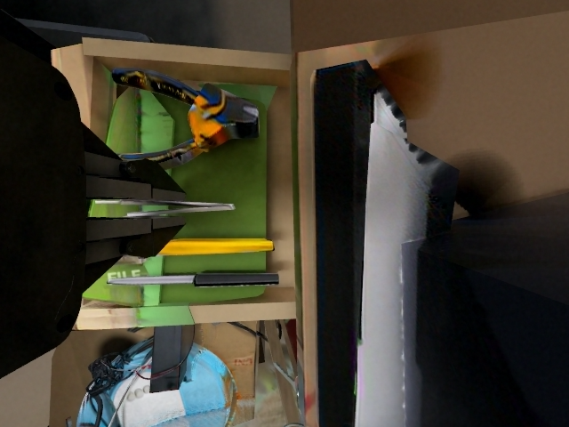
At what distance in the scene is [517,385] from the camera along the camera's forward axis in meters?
0.066

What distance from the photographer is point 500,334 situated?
70 millimetres

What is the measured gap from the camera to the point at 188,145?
6.17 inches

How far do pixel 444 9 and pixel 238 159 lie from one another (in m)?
0.177

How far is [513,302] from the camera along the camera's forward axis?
0.065 m

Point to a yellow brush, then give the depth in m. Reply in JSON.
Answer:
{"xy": [201, 245], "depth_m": 0.166}

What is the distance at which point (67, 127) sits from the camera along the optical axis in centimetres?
6.1

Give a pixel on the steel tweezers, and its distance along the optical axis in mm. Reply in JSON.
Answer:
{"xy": [145, 213], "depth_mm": 150}

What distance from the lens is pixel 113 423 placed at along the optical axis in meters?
0.385

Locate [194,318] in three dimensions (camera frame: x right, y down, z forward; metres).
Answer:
(-0.079, 0.092, 0.181)

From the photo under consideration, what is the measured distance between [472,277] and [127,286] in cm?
22.8

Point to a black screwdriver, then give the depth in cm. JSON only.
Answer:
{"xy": [179, 279], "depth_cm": 17.4}

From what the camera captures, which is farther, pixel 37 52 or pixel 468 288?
pixel 37 52

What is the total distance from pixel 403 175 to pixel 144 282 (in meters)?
0.205

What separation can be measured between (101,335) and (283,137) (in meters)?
0.529

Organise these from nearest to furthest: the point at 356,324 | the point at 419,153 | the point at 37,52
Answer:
the point at 419,153 < the point at 356,324 < the point at 37,52

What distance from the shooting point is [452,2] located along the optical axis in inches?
5.38

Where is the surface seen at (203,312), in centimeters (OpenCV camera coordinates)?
(-7.1, 8.7, 18.1)

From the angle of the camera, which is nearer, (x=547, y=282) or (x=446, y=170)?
(x=547, y=282)

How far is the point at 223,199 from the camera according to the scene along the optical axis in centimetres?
18.3
